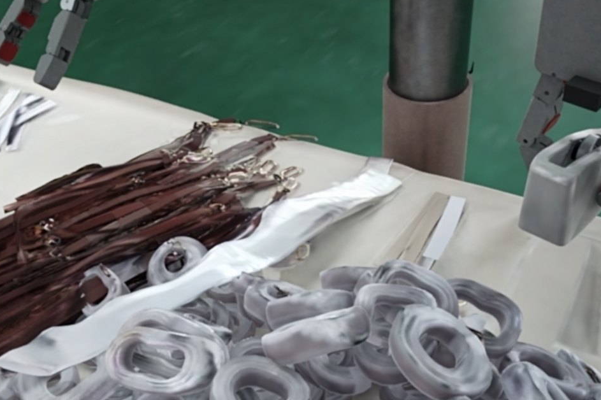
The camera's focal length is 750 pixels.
To grasp the strap coil at [406, 332], the gripper must open about 4.0 inches.
The long white plastic strip at [278, 234] has a depth from the camera of 41.8 inches.
